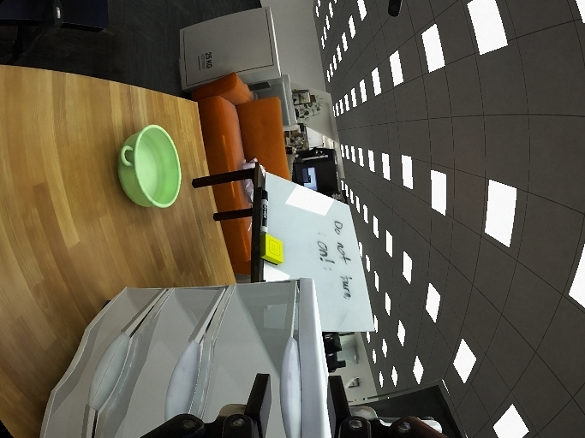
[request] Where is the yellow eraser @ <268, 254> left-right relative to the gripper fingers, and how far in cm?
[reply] 6 to the left
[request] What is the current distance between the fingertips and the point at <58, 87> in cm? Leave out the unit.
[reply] 43
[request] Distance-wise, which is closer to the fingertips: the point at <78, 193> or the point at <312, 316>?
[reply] point at <312, 316>
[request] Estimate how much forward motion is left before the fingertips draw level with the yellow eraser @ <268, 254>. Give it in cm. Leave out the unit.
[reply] 36
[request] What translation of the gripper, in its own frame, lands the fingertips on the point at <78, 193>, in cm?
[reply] 31 to the left, 13 up, 13 forward
